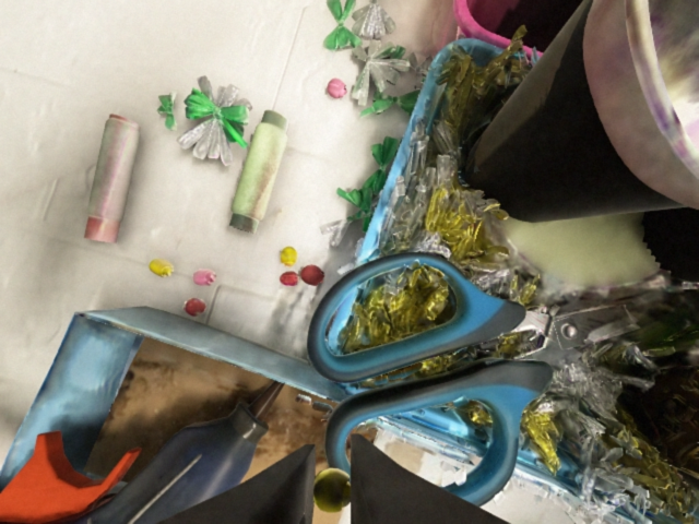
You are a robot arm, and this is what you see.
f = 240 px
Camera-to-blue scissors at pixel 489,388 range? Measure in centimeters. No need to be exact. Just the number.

9

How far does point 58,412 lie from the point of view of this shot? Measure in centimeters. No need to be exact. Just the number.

10

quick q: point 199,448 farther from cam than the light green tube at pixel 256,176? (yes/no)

No

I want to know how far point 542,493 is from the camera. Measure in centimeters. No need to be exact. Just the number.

10

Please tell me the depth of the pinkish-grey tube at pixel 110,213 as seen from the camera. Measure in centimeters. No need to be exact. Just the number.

12

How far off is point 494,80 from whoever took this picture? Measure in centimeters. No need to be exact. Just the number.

11

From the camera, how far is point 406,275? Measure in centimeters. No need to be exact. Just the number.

11

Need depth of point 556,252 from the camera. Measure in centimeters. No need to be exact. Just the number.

11

